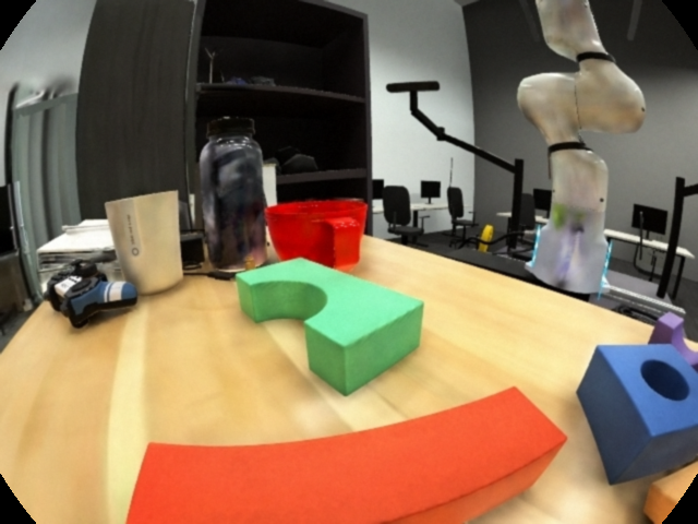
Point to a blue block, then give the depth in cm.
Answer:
(637, 383), 7.6 cm

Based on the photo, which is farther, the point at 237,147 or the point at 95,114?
the point at 95,114

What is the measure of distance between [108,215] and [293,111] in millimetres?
1236

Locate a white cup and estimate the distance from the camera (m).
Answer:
(154, 263), 0.266 m

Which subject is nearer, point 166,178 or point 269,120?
point 166,178

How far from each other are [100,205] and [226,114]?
772mm

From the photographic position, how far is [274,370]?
6.75 inches

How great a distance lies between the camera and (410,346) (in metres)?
0.187

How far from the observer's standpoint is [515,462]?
0.209 ft

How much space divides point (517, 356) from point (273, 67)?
1.635 meters

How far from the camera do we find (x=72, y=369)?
134mm

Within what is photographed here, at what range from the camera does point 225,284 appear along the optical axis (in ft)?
1.038

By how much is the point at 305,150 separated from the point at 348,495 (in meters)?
1.588

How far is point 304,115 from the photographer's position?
1.335 m

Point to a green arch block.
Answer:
(359, 340)

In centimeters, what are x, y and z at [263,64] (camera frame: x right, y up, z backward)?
(-45.8, 105.4, -120.0)

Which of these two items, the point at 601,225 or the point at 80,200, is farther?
the point at 80,200

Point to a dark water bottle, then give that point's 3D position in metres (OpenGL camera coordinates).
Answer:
[226,223], at (-0.157, 0.050, -0.334)

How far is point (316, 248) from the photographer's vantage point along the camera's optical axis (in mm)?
320

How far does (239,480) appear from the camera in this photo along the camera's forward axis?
6.2cm

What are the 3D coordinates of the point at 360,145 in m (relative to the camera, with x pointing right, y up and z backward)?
(0.053, 0.541, -1.231)
